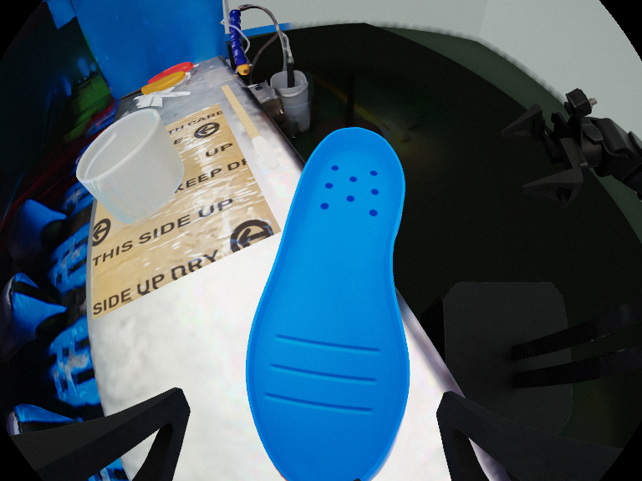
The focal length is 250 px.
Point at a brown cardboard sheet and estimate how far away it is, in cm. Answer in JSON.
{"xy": [219, 185], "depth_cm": 20.2}
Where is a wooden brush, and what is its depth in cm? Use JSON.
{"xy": [252, 130], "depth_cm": 23.8}
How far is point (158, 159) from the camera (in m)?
0.169
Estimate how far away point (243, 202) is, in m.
0.192
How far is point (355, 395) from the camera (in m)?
0.117
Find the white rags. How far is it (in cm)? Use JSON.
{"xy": [152, 98], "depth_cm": 30.2}
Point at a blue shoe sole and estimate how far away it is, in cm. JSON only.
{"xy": [351, 192], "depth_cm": 17.1}
